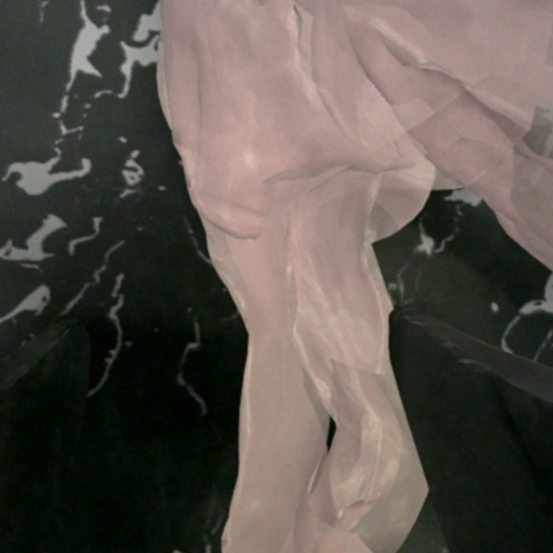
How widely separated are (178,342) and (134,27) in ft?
0.295

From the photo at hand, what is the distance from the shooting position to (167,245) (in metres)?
0.157

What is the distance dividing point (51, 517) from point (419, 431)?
0.085 metres

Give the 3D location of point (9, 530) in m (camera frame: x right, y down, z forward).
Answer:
(-0.047, 0.045, 0.098)

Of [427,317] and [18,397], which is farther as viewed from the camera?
[427,317]

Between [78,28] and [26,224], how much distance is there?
0.186 feet

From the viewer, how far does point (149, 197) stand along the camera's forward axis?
0.157 metres

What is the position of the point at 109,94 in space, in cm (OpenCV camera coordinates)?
(-4.7, -5.1, 15.6)

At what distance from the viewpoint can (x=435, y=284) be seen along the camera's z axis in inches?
6.37

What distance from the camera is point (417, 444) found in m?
0.137

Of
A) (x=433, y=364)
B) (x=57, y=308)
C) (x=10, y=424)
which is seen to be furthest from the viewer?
(x=57, y=308)

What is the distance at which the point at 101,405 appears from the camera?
15.4 centimetres

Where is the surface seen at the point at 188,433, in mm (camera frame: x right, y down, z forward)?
(-25, 44, 156)

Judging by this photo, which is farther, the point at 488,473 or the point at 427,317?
the point at 427,317

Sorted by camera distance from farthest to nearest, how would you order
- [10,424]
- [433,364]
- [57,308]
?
[57,308], [433,364], [10,424]

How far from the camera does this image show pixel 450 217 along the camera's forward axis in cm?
16.2

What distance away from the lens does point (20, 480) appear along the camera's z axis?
10.3cm

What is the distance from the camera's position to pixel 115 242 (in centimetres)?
15.6

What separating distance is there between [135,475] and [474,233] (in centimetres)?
12.0

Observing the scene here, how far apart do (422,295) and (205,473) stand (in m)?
0.081

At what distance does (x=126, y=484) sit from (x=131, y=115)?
104 mm

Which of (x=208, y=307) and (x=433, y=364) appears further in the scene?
(x=208, y=307)

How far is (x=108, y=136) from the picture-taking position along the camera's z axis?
0.156 m
